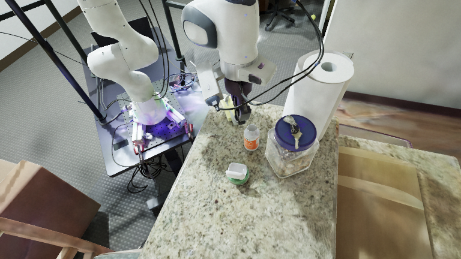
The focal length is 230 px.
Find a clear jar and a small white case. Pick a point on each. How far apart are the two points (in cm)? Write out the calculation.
Clear jar: pixel (289, 159), depth ≈ 62.0 cm
Small white case: pixel (239, 173), depth ≈ 66.7 cm
Offset in the image plane ≈ 14.2 cm
Depth offset = 66.7 - 62.0 = 4.7 cm
Total distance = sqrt(offset in the image plane^2 + depth offset^2) = sqrt(14.2^2 + 4.7^2) = 15.0 cm
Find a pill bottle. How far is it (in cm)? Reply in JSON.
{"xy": [249, 135], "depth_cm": 72.8}
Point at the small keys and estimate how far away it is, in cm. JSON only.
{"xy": [295, 133], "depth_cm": 60.9}
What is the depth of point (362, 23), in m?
1.65
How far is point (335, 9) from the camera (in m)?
1.64
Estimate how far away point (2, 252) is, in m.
1.03
